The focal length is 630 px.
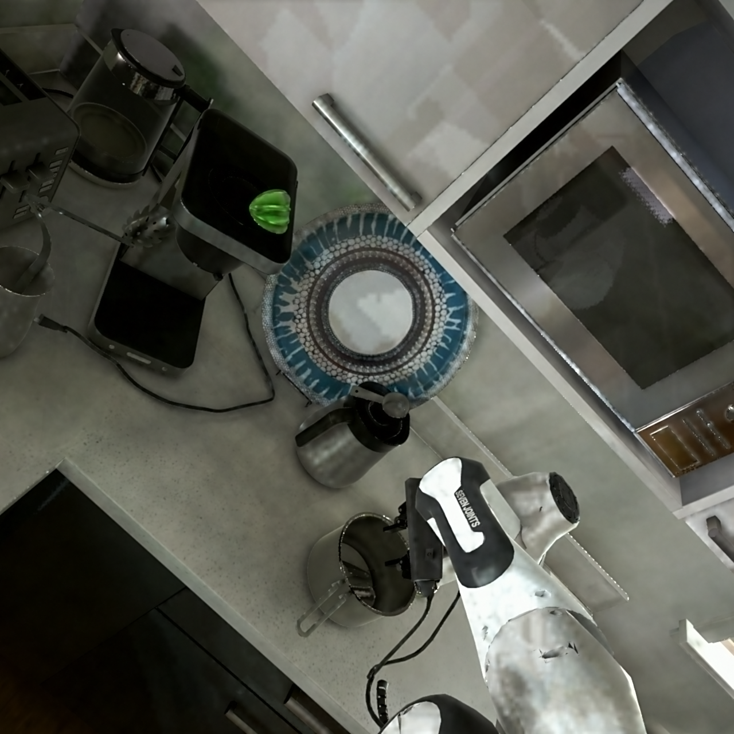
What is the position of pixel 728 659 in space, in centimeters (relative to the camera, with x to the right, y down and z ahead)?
(88.4, 71.6, 152.8)

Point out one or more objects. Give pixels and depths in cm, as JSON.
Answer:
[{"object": "electric kettle", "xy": [124, 118], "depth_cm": 111.4}, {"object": "steel jug", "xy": [331, 457], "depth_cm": 112.8}, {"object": "steel pasta spoon", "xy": [152, 219], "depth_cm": 102.0}, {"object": "black power cord", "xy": [45, 323], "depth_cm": 91.7}]

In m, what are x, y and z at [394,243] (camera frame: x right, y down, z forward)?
(0.054, -0.242, 1.225)

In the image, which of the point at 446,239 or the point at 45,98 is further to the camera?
the point at 45,98

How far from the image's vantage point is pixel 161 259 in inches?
42.98

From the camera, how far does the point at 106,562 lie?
1.026 meters

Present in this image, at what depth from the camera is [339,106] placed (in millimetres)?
789

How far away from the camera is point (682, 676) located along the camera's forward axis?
1596mm

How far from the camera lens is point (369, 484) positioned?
126.5 cm

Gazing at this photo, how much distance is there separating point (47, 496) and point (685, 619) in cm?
142.2

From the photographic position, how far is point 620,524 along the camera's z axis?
1.423 m

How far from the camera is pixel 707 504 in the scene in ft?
2.916

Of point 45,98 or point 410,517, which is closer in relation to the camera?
point 410,517

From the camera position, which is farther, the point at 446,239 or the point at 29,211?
the point at 29,211

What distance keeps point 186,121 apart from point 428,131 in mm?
712

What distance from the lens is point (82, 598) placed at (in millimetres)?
1117

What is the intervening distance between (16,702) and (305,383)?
1038 mm

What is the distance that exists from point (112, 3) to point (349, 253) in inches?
26.09
